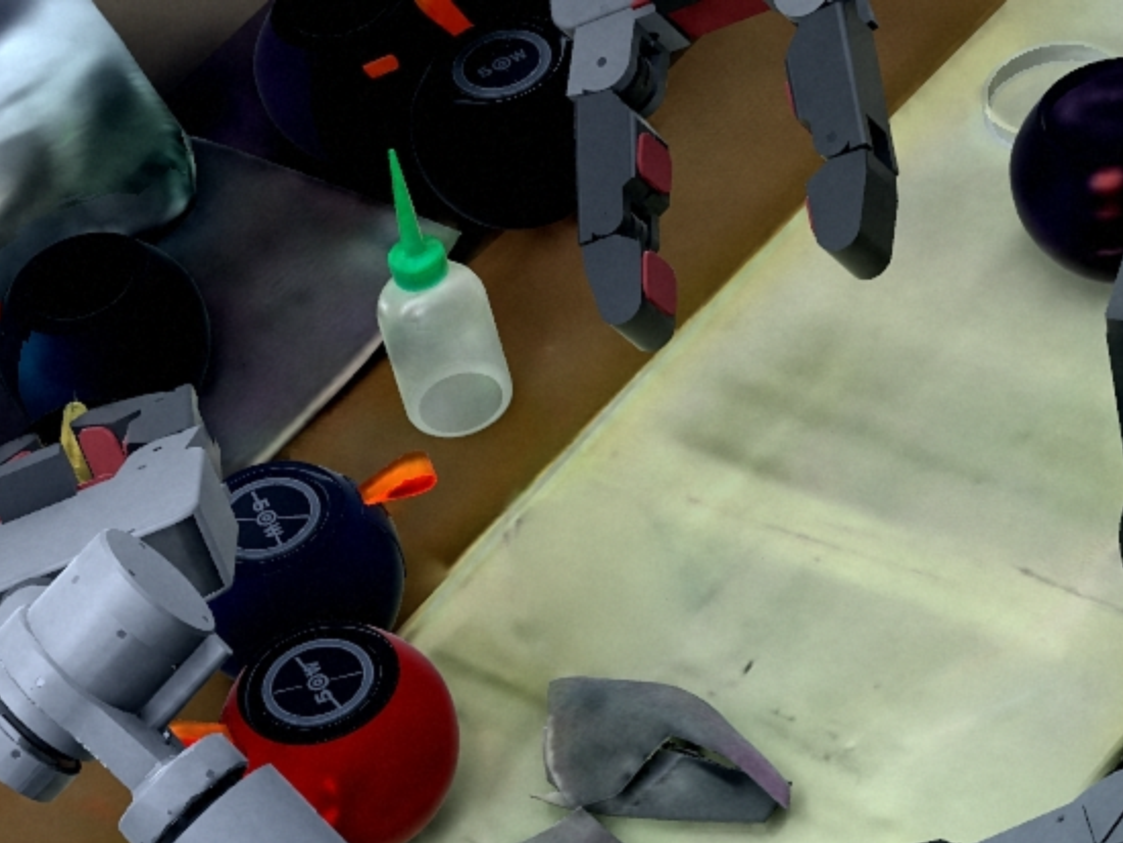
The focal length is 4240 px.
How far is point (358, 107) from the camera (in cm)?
265.9
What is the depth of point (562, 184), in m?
2.59
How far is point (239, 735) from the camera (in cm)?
228.8
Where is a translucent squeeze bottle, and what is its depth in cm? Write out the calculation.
Pixel: (454, 382)
Opposite edges: (392, 368), (498, 334)
Size in the image = sqrt((498 - 392)^2 + (368 - 334)^2) = 111 px
True size: about 6.5 cm
Distance from the camera = focal length * true size / size in the image = 4240 * 6.5 / 111 = 248.3 cm
